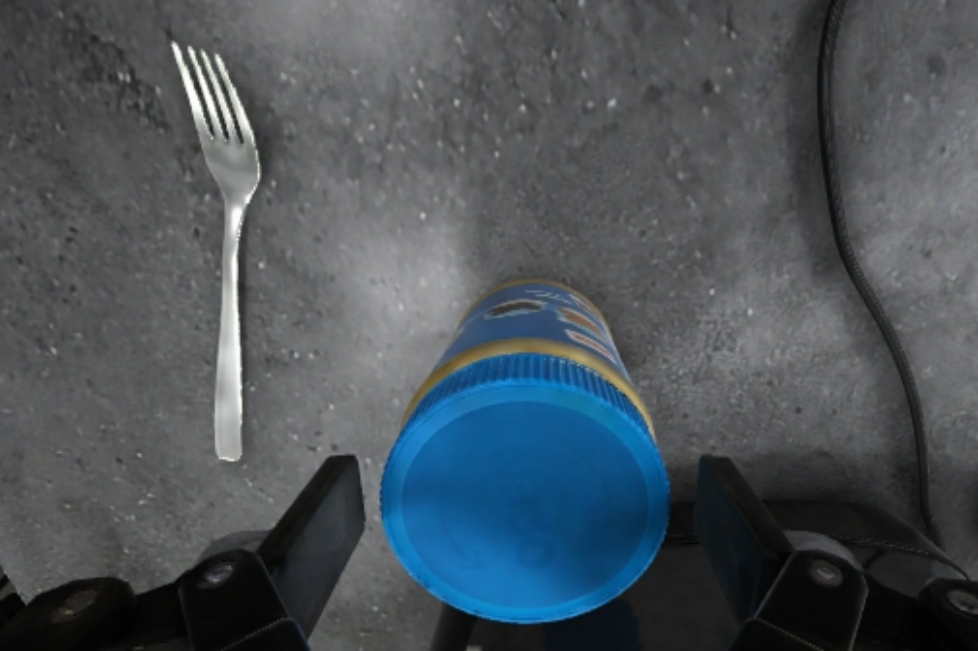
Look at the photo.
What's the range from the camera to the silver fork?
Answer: 20.9cm
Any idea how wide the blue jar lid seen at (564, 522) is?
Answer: 7.3cm
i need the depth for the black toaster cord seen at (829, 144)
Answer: 19.7cm
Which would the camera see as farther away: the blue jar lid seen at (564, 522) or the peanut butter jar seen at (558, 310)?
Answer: the peanut butter jar
